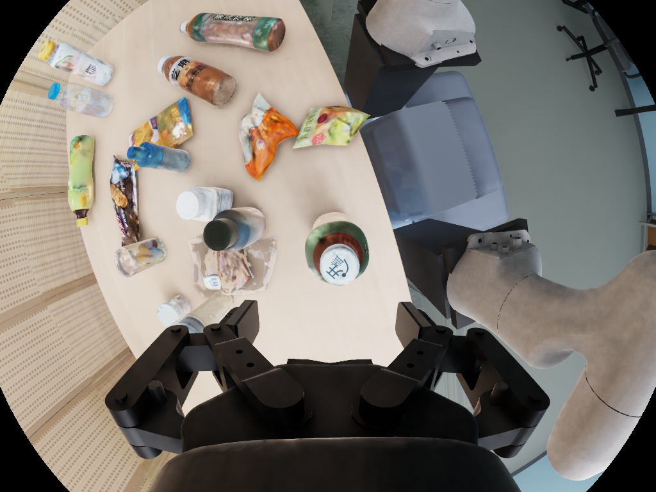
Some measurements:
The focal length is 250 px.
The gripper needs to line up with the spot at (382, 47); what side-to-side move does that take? Looks like 9.7 cm right.
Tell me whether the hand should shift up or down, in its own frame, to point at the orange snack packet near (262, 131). You'd move up.
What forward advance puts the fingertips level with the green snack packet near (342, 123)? 22.8 cm more.
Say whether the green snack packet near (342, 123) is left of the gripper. No.
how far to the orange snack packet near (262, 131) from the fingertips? Close to 31.3 cm.
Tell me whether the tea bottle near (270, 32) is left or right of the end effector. Left, no doubt.
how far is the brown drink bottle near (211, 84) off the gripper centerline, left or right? I'd say 18.0 cm left.
